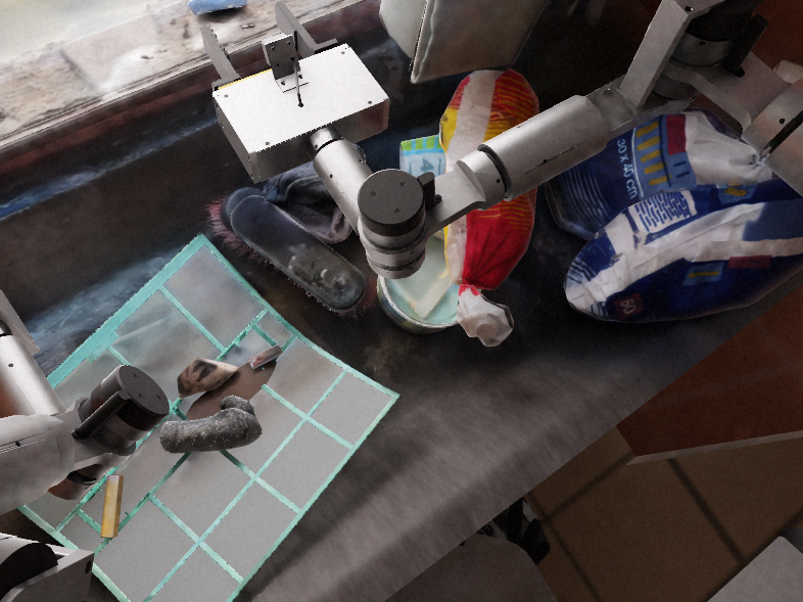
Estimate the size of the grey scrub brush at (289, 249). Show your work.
True size ≈ 18.6 cm
Edges: (235, 207), (360, 304)
Size in pixels = sqrt((360 - 235)^2 + (304 - 207)^2) = 158 px
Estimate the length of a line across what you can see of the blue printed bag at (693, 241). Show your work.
True size ≈ 14.7 cm
Edges: (687, 190), (704, 315)
Size in pixels = sqrt((704 - 687)^2 + (315 - 190)^2) = 126 px
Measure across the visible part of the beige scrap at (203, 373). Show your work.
True size ≈ 6.3 cm
Edges: (176, 382), (232, 364)
Size in pixels = sqrt((232 - 176)^2 + (382 - 364)^2) = 59 px
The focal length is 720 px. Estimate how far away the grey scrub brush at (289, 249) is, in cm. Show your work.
Depth = focal length * true size / size in pixels = 720 * 18.6 / 158 = 84.8 cm
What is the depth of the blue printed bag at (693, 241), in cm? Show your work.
Depth = focal length * true size / size in pixels = 720 * 14.7 / 126 = 84.0 cm
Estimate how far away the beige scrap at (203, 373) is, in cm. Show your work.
Depth = focal length * true size / size in pixels = 720 * 6.3 / 59 = 76.9 cm
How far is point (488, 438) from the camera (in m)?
0.784
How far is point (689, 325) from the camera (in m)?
0.860
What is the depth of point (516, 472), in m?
0.748
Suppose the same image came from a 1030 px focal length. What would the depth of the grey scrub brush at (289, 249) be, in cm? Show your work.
Depth = focal length * true size / size in pixels = 1030 * 18.6 / 158 = 121.3 cm
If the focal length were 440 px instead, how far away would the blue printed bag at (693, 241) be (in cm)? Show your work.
Depth = focal length * true size / size in pixels = 440 * 14.7 / 126 = 51.3 cm
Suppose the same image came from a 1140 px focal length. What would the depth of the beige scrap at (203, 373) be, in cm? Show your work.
Depth = focal length * true size / size in pixels = 1140 * 6.3 / 59 = 121.7 cm
